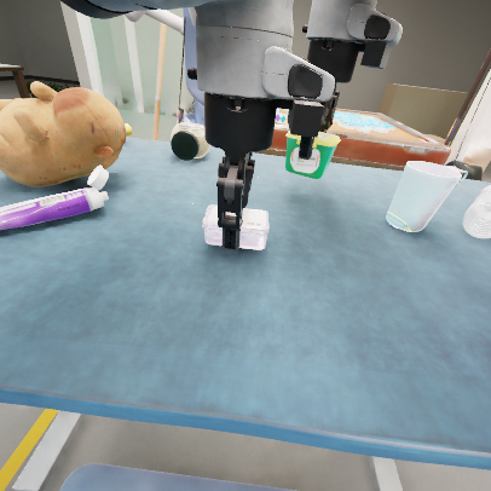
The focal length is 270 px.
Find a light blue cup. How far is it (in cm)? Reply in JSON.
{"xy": [417, 203], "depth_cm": 42.2}
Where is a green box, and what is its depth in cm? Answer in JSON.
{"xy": [323, 154], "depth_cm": 45.5}
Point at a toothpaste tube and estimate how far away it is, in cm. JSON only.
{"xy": [23, 214], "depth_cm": 34.4}
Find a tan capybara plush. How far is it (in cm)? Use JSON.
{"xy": [47, 127], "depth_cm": 40.6}
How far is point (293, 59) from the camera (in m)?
0.224
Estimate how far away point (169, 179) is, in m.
0.539
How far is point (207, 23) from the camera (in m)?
0.214
